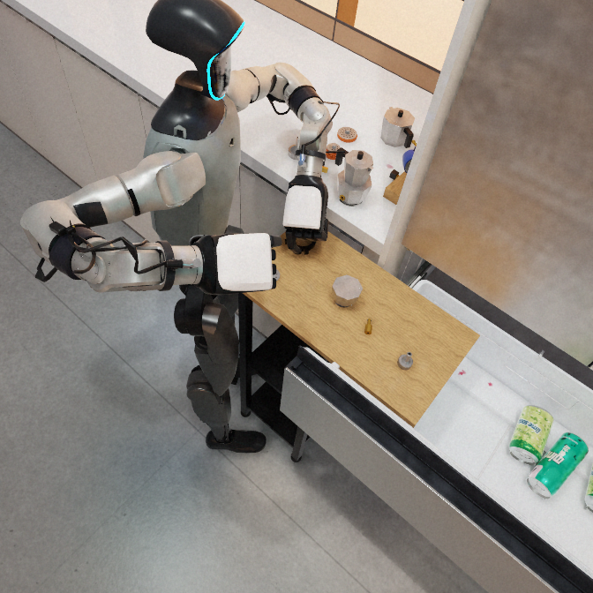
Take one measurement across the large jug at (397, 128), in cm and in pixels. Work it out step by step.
True span ~ 9.6 cm
Endpoints: (395, 147), (400, 108)
Span in the image = sqrt((400 - 395)**2 + (147 - 108)**2) = 39 px
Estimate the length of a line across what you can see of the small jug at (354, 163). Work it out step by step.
True span ~ 7.8 cm
Endpoints: (351, 186), (356, 150)
Span in the image = sqrt((356 - 351)**2 + (186 - 150)**2) = 36 px
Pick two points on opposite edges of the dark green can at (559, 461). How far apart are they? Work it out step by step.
True span ~ 15.2 cm
Endpoints: (535, 493), (580, 436)
Span in the image = sqrt((580 - 535)**2 + (493 - 436)**2) = 73 px
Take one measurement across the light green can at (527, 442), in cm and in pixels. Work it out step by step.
True span ~ 12.6 cm
Endpoints: (521, 462), (540, 406)
Span in the image = sqrt((540 - 521)**2 + (462 - 406)**2) = 59 px
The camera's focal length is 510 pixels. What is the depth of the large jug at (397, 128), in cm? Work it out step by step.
Depth = focal length * true span / span in the image = 510 * 9.6 / 39 = 125.5 cm
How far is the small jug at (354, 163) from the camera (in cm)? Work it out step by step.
Depth = focal length * true span / span in the image = 510 * 7.8 / 36 = 110.5 cm
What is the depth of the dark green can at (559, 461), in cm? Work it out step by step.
Depth = focal length * true span / span in the image = 510 * 15.2 / 73 = 106.2 cm
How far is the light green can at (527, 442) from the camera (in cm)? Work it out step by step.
Depth = focal length * true span / span in the image = 510 * 12.6 / 59 = 108.9 cm
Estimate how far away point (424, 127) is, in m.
0.868
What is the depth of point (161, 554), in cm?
145.3
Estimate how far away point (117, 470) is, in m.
1.576
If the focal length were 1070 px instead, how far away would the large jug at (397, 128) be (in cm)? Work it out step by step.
Depth = focal length * true span / span in the image = 1070 * 9.6 / 39 = 263.4 cm
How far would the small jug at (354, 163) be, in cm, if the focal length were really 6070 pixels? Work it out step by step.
Depth = focal length * true span / span in the image = 6070 * 7.8 / 36 = 1315.2 cm
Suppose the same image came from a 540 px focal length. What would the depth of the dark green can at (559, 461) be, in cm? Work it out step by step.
Depth = focal length * true span / span in the image = 540 * 15.2 / 73 = 112.4 cm
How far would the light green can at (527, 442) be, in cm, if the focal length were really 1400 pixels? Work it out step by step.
Depth = focal length * true span / span in the image = 1400 * 12.6 / 59 = 299.0 cm
